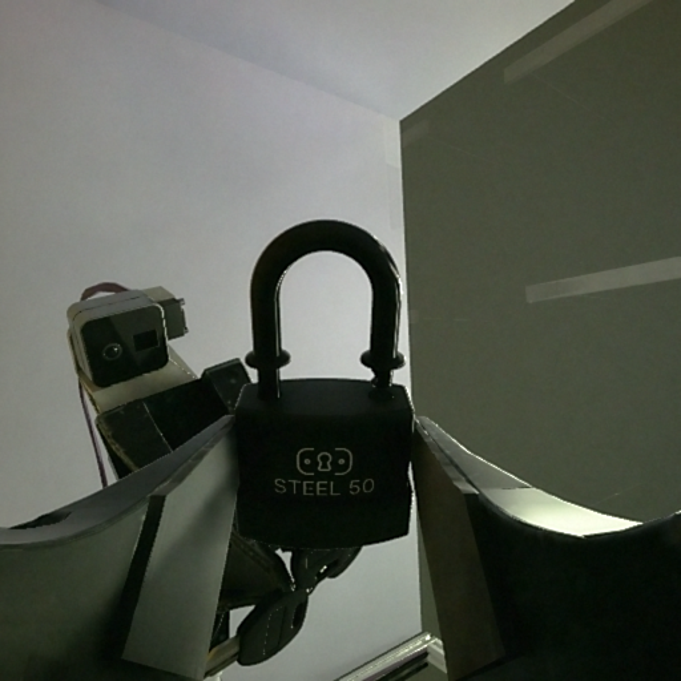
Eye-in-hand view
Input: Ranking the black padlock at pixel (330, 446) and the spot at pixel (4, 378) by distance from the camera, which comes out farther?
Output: The spot at pixel (4, 378).
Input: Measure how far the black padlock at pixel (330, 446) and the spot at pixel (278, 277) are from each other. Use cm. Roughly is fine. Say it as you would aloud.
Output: Five centimetres.
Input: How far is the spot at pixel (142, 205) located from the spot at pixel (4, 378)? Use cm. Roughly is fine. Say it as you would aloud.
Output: Twenty-eight centimetres.
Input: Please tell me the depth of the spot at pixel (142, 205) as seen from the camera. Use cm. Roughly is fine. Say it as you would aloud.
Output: Sixty-three centimetres.
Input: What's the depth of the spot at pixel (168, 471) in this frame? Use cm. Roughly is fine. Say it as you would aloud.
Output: Ten centimetres.
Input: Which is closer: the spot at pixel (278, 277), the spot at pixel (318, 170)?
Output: The spot at pixel (278, 277).
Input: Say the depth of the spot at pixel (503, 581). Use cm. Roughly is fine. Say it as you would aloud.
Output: Seven centimetres.
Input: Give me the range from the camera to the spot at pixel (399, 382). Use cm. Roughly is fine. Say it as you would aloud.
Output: Ninety centimetres.
